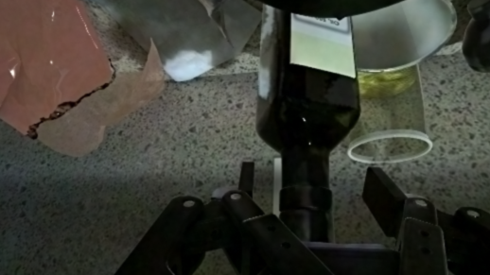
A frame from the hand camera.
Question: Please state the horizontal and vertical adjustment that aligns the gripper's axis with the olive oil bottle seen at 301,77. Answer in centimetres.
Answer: left by 0.6 centimetres / up by 5.7 centimetres

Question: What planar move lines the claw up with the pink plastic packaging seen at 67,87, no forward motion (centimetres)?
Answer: left by 24.5 centimetres / up by 2.6 centimetres

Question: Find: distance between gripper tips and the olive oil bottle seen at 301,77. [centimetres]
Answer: approx. 5.8 centimetres

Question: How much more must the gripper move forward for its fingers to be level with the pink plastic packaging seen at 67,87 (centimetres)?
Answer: approx. 16.4 centimetres

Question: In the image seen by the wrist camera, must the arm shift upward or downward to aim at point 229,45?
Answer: up

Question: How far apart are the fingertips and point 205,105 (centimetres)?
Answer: approx. 31.2 centimetres

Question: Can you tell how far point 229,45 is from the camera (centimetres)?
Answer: approx. 39.2 centimetres

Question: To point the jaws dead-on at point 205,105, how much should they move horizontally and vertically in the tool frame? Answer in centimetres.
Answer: left by 11.8 centimetres / down by 2.2 centimetres

